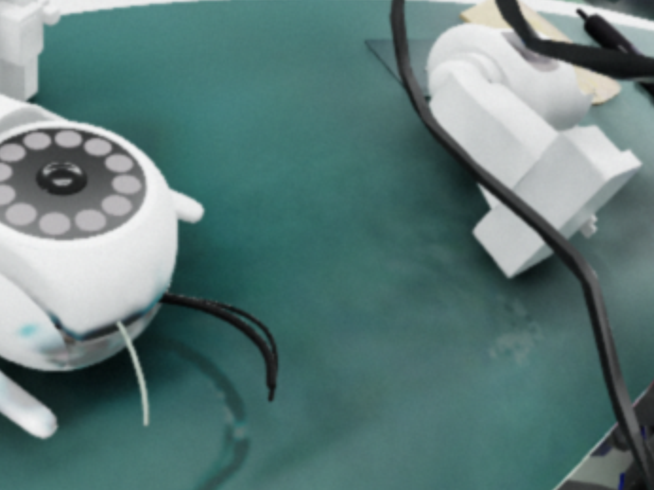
1. I'm checking: point (x=418, y=441) further than 0.6 meters from the camera? Answer yes or no.
no
2. the depth at point (x=273, y=377) (meters)? Tell me briefly.
Roughly 0.191 meters from the viewpoint.
3. How far away does point (x=310, y=265) sit from the point where this was shot (meters)? Tell me briefly.
Around 0.283 meters.
4. Is point (x=301, y=157) further back in the scene than point (x=286, y=237)? Answer yes or no.
yes
5. Could you estimate how far point (x=643, y=280) is from the camera (meters)? Answer in a sentence.
The depth is 0.393 meters.
6. For the log: distance between point (x=418, y=441) and point (x=310, y=265) (meters)? Tell me briefly.
About 0.095 meters apart.
7. Less than 0.5 meters between the lens and point (x=322, y=460)? Answer yes or no.
yes
